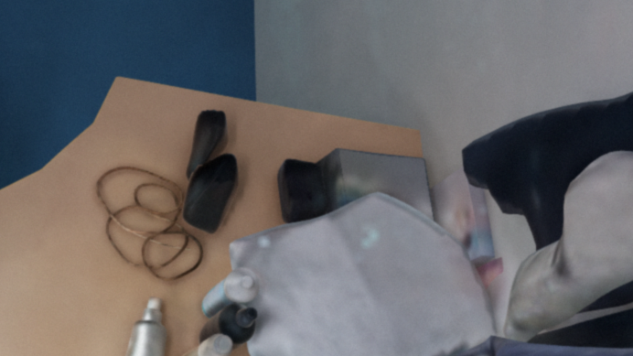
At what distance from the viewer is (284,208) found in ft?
3.497

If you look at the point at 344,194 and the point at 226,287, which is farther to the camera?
the point at 344,194

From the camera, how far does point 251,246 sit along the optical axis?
971 millimetres

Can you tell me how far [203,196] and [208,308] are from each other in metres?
0.141

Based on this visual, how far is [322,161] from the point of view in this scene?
1110mm

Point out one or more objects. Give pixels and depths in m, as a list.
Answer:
- beige cosmetic bottle (220, 349): 0.844 m
- black case (204, 193): 0.971 m
- small light blue bottle (221, 294): 0.921 m
- silver metal bottle (144, 331): 0.910 m

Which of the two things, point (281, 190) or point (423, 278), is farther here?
point (281, 190)

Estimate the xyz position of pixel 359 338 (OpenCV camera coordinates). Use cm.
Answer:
(5.3, 20.0, 96.1)

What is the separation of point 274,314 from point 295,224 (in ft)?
0.403

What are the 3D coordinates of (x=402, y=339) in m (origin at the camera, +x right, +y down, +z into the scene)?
(0.109, 0.202, 0.967)

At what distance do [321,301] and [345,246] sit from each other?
0.265 feet

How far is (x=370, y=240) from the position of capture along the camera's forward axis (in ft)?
3.342

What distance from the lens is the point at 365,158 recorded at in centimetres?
109.6

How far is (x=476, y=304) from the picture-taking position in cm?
101.7

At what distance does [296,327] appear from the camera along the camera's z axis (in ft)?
3.122

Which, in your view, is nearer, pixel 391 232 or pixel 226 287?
pixel 226 287

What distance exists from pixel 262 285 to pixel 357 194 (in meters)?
0.198

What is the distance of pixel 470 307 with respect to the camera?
1.010 m
